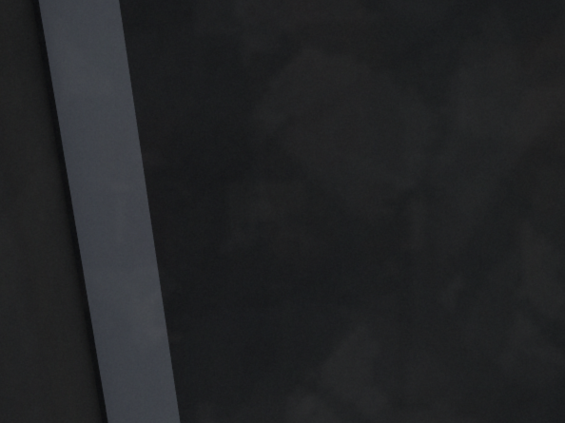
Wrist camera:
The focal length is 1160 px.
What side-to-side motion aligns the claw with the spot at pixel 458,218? 8.1 cm right
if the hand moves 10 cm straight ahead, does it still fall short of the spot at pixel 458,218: yes
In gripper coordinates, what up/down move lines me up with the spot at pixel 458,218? 10.6 cm down
